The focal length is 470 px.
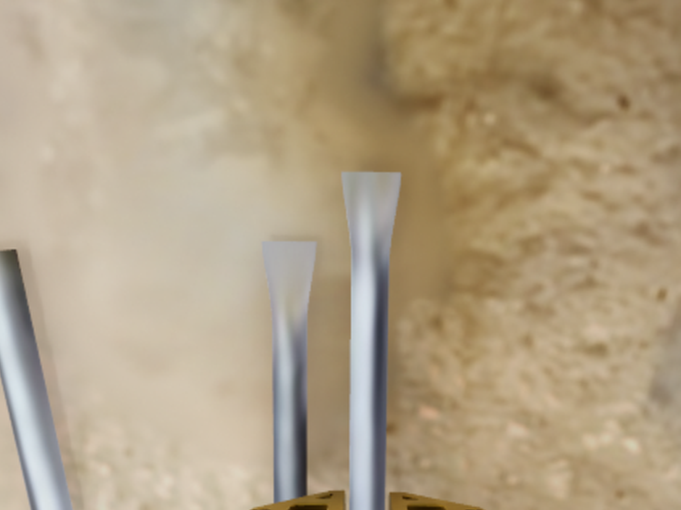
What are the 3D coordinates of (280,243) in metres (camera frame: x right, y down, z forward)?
(-0.019, -0.003, 0.150)

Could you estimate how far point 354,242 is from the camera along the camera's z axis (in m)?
0.14

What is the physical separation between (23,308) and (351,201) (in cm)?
11.2

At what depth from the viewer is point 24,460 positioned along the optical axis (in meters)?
0.15

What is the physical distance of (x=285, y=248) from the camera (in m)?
0.15

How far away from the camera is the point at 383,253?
13.6cm

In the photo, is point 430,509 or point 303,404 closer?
point 430,509

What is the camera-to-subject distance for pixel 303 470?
0.498ft

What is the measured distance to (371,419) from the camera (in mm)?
137

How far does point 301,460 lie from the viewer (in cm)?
15.1

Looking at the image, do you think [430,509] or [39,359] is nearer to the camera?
[430,509]

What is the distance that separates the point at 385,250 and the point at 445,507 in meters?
0.07

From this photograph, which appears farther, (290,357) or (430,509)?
(290,357)

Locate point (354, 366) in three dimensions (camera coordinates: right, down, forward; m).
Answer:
(0.004, 0.033, 0.139)

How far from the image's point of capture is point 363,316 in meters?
0.14

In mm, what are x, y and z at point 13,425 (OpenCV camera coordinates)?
(-105, 55, 153)

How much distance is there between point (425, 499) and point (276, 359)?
62mm

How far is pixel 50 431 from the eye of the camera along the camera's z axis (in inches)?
6.22

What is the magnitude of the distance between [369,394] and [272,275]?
0.157ft

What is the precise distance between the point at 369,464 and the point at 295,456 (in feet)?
0.09
